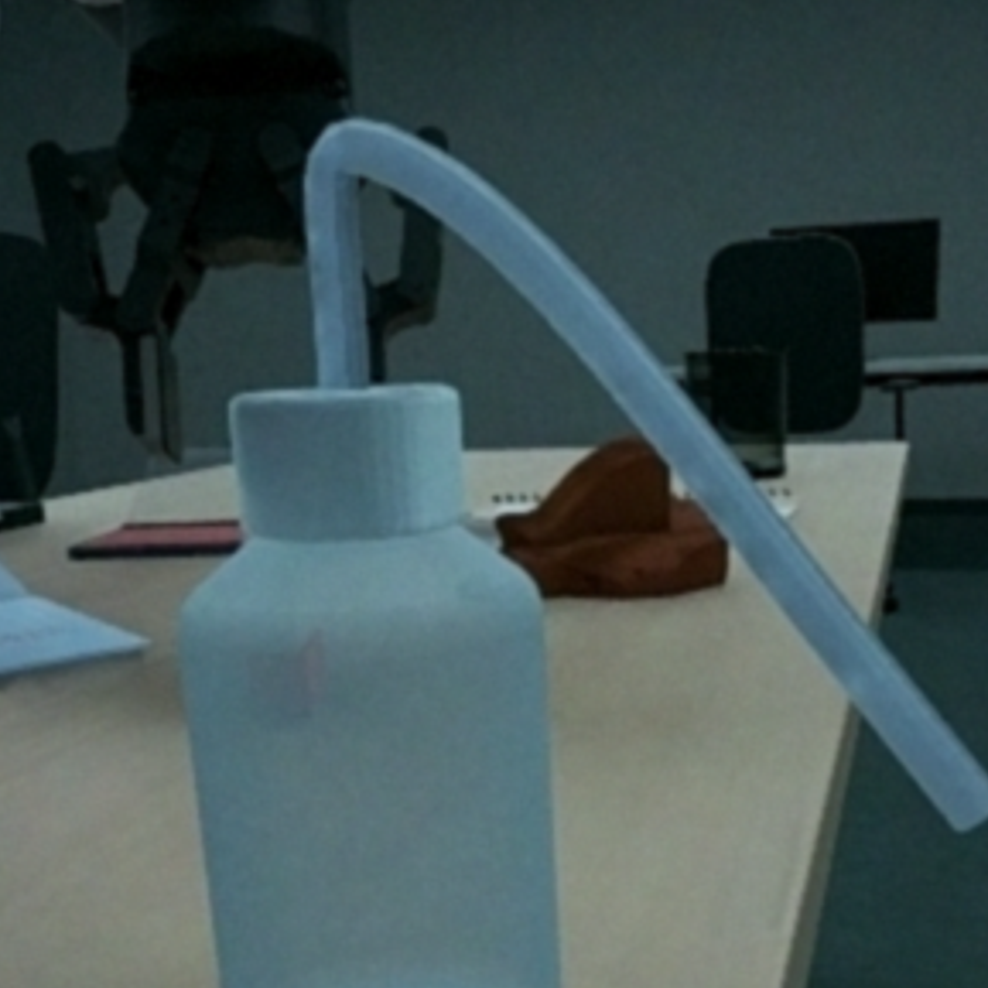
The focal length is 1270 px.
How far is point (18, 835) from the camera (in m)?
0.31
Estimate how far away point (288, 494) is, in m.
0.17
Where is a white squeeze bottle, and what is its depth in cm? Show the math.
Position in the image: (408, 811)
Opposite edges: (202, 845), (553, 822)
Size in pixels = sqrt((553 - 202)^2 + (845 - 822)^2) = 352 px
Real size ≈ 5.1 cm
Depth = focal length * real size / size in pixels = 1270 * 5.1 / 352 = 18.4 cm
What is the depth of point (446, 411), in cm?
17.6
